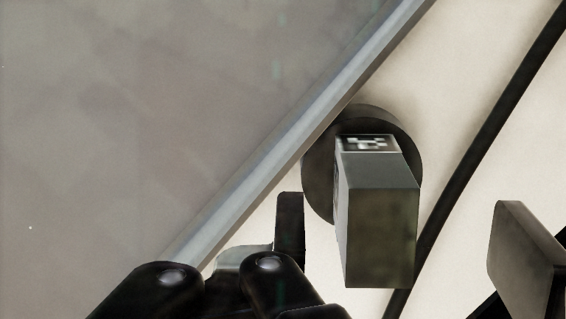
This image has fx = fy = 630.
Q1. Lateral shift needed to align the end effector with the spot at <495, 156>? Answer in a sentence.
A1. The side-to-side move that centers the gripper on the spot at <495, 156> is 4.7 cm to the right.

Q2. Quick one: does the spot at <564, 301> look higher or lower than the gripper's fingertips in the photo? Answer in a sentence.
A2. In the photo, the spot at <564, 301> appears lower than the gripper's fingertips.

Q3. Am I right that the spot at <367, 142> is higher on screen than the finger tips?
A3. Yes.

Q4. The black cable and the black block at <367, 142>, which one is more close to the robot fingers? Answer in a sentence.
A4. Between the black block and the black cable, the end-of-arm tool is nearest to the black block.

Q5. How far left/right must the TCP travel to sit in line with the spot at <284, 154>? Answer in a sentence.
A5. Measured left/right from the fingertips, the spot at <284, 154> sits 3.1 cm to the left.

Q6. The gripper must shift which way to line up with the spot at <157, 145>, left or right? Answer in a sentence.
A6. Measured against the claw, the spot at <157, 145> lies left.

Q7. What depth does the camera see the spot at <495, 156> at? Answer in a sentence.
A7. The depth at the spot at <495, 156> is 23.3 cm.

